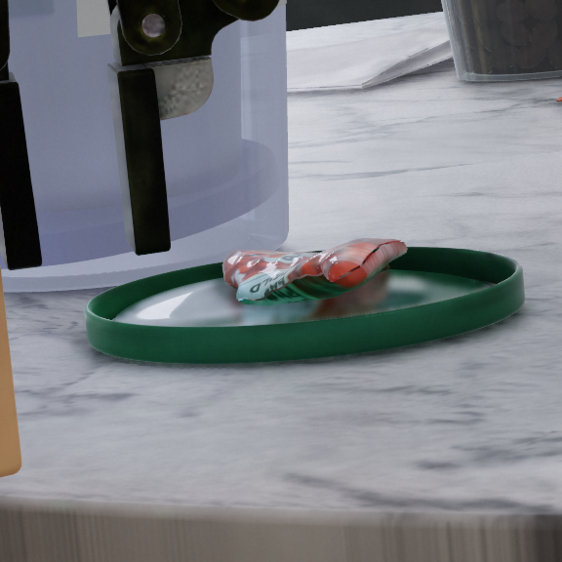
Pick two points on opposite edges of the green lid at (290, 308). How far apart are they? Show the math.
Physical span ~ 8.5 cm
Edges: (85, 324), (524, 290)
Apparent span = sqrt((524 - 85)**2 + (324 - 290)**2) = 440 px
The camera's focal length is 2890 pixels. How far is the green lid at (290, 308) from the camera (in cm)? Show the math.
Distance from the camera = focal length * physical span / apparent span = 2890 * 8.5 / 440 = 55.8 cm
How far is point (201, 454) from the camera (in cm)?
46.6
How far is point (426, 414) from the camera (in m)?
0.479
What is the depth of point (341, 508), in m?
0.420
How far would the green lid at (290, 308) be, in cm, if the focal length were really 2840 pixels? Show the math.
Distance from the camera = focal length * physical span / apparent span = 2840 * 8.5 / 440 = 54.9 cm
